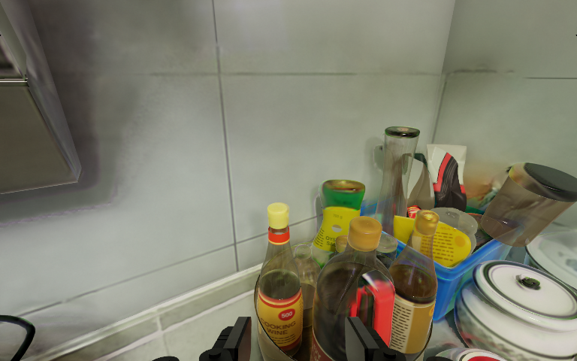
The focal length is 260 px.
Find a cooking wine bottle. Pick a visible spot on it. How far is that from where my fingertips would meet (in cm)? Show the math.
Where the fingertips would meet: at (298, 337), depth ≈ 14.5 cm
Cooking wine bottle: at (288, 290), depth ≈ 36.2 cm
Forward = object depth - fingertip depth = 36.2 - 14.5 = 21.7 cm
Right of the fingertips ≈ -0.6 cm
Down from the fingertips ≈ 6.5 cm
Straight-line distance = √(forward² + right² + down²) = √(21.7² + (-0.6)² + 6.5²) = 22.7 cm
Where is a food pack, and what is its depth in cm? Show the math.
Pixel: (451, 173)
Edges: (431, 178), (462, 178)
Span in pixels = 462 - 431 = 31 px
Real span ≈ 7.1 cm
Distance from the camera = focal length · real span / span in pixels = 260 · 7.1 / 31 = 59.5 cm
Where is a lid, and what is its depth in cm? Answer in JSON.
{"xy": [534, 283], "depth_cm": 38.7}
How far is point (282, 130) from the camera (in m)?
0.482
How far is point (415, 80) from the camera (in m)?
0.634
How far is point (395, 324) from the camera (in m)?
0.370
